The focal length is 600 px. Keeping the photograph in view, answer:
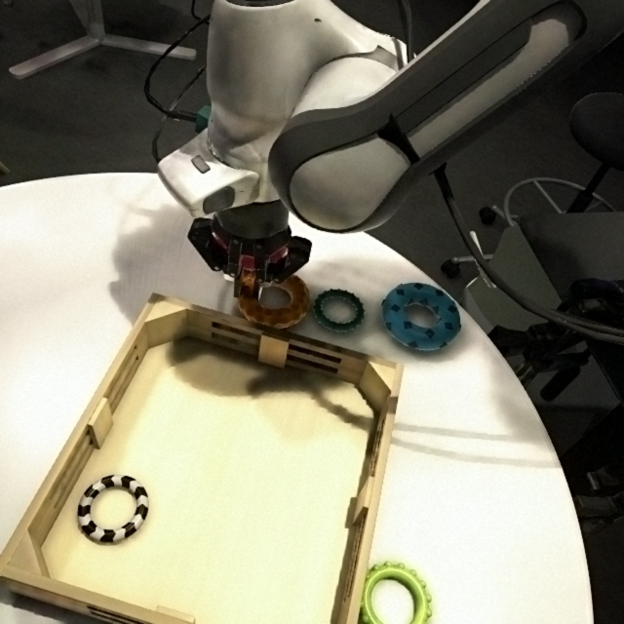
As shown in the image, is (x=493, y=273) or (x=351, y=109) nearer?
(x=351, y=109)

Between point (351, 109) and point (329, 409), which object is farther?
point (329, 409)

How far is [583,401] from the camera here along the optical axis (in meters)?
1.450

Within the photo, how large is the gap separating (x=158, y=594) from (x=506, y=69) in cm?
47.7

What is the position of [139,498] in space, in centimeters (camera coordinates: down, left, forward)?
(17.0, 15.7, 54.3)

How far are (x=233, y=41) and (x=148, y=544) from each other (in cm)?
42.3

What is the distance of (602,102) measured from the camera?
1.829 meters

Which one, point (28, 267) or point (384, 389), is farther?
point (28, 267)

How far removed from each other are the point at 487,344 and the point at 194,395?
1.170ft

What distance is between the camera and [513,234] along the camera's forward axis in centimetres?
170.9

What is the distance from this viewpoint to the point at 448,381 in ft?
2.254

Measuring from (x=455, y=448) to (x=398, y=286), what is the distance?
21.1cm

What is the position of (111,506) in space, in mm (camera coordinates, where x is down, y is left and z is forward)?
(178, 183, 544)

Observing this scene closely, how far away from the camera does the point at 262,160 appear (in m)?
0.504

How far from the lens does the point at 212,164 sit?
51.8cm

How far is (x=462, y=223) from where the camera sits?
16.47 inches

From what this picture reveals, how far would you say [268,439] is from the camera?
0.607 metres
